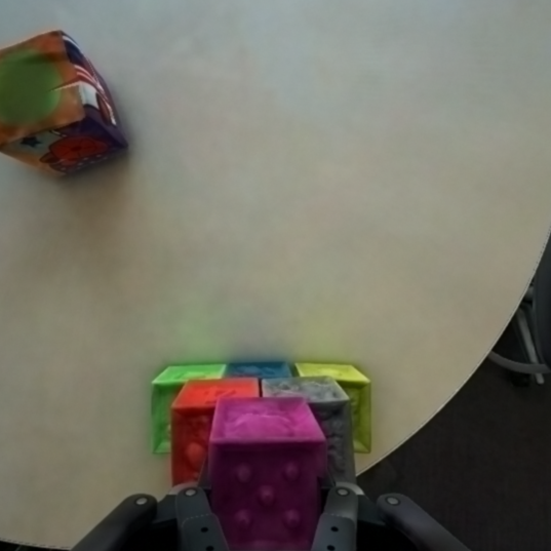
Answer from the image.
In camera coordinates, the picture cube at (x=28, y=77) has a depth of 0.245 m.
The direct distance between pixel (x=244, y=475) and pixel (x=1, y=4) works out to 0.485 m.
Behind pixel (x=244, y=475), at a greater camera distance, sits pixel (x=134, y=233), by 0.164 m.
